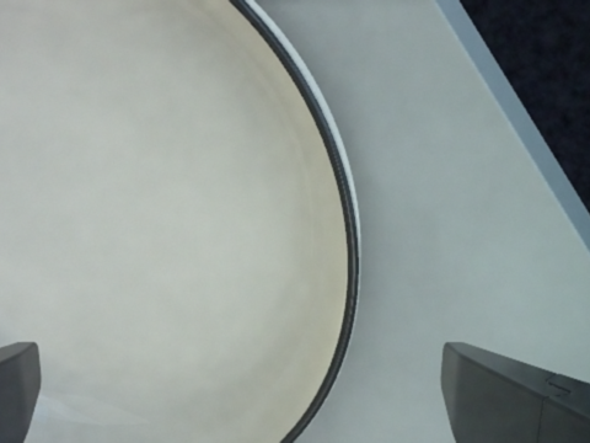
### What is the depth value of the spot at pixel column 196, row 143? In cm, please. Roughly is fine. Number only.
27

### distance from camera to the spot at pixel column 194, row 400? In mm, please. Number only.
300

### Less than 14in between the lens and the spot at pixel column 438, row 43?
yes

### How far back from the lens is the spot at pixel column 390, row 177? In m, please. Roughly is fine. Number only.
0.26

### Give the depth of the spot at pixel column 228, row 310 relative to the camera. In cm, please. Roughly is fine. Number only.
29

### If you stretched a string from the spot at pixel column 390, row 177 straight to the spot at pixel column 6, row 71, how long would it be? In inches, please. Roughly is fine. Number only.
5

